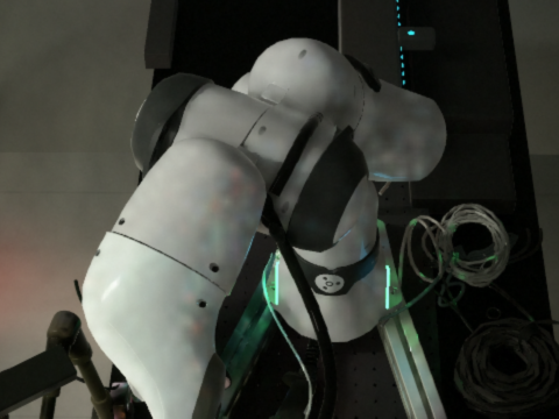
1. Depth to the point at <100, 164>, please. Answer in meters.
I'd say 2.94m.
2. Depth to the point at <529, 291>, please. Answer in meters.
I'd say 1.74m.
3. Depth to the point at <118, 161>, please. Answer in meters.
I'd say 2.95m.
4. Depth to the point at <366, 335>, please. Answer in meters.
I'd say 1.68m.
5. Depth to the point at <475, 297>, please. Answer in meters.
I'd say 1.74m.
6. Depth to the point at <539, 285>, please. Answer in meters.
I'd say 1.75m.
